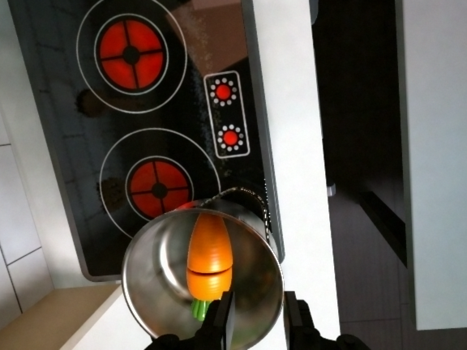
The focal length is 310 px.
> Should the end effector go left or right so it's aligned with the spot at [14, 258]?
Left.
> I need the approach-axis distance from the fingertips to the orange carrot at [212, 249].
53 millimeters.
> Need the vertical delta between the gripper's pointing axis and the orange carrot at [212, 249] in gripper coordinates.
17 millimeters up.
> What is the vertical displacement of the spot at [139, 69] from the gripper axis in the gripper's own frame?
156 millimeters up.
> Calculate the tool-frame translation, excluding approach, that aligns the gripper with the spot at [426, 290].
211 millimeters right, then 96 millimeters down.
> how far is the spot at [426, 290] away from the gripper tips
303 millimeters.
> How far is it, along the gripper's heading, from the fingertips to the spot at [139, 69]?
83 millimeters.
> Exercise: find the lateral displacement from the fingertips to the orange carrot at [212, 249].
36 millimeters left.
